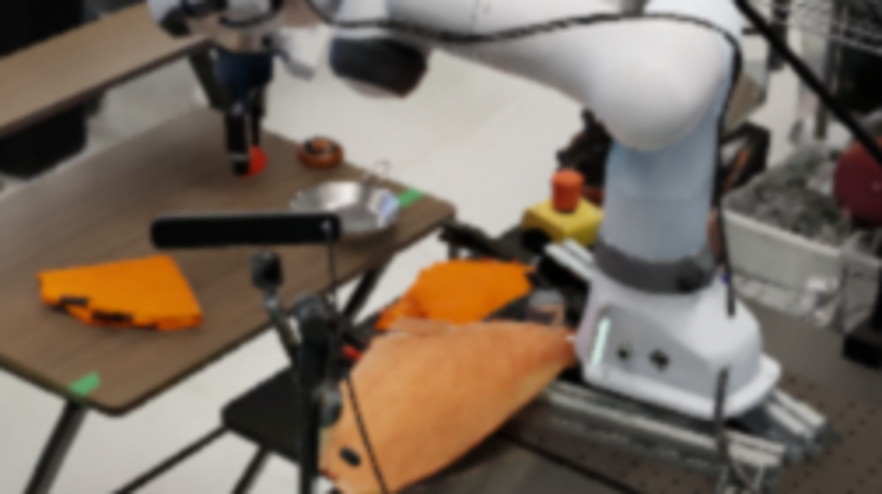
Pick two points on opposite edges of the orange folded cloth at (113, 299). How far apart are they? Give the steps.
Actual size ≈ 15.7 cm
Endpoints: (52, 308), (188, 289)
Size in the image = √((188 − 52)² + (308 − 289)²) = 137 px
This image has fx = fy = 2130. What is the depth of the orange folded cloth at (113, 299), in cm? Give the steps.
Depth = focal length × actual size ÷ size in the image = 2130 × 15.7 ÷ 137 = 244.1 cm
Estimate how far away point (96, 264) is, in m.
2.585
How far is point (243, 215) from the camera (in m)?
1.983
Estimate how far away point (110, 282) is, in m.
2.525
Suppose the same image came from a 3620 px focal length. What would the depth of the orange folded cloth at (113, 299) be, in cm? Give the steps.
Depth = focal length × actual size ÷ size in the image = 3620 × 15.7 ÷ 137 = 414.8 cm
